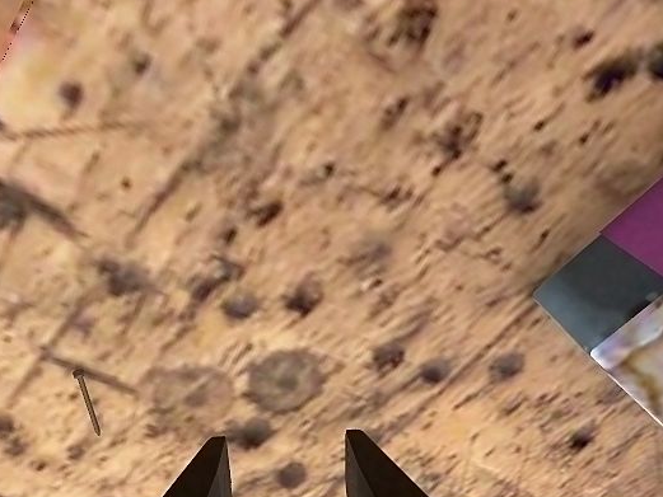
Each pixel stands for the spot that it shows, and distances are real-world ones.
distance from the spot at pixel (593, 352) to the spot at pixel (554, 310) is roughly 18 millimetres
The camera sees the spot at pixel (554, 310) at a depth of 159 millimetres.
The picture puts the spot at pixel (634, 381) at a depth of 148 millimetres.
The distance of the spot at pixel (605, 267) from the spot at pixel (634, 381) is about 28 millimetres.
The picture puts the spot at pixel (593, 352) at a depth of 143 millimetres.
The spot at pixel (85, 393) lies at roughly 158 millimetres from the camera.
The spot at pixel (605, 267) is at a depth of 156 millimetres.
